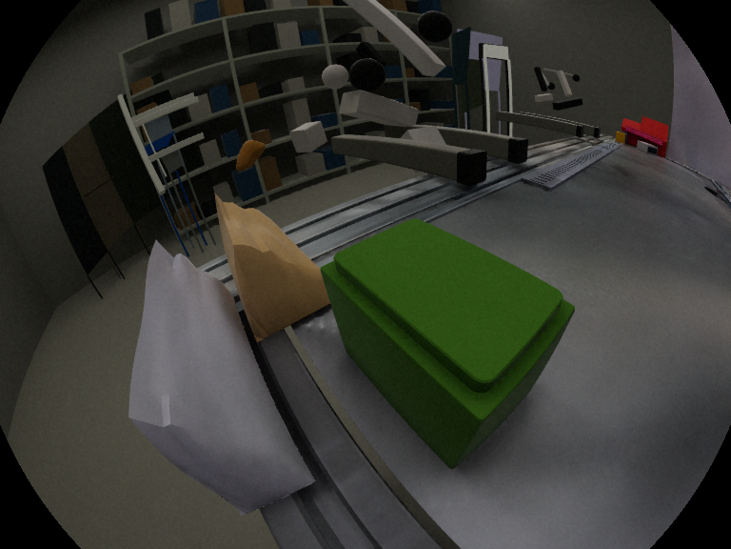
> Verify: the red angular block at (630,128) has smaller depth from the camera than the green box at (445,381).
No
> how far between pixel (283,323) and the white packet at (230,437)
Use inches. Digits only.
3.0
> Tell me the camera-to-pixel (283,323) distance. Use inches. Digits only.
5.2
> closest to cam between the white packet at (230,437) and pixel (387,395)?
white packet at (230,437)
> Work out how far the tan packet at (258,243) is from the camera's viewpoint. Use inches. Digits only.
5.2
